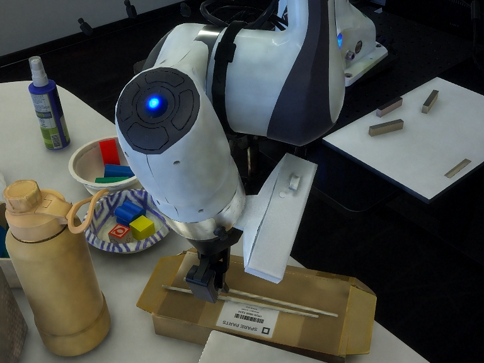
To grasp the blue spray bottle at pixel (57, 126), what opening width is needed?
2.0 inches

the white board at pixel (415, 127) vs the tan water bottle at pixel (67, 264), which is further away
The white board

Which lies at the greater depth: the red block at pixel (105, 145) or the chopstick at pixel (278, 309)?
The red block

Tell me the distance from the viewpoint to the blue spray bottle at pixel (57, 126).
43.6 inches

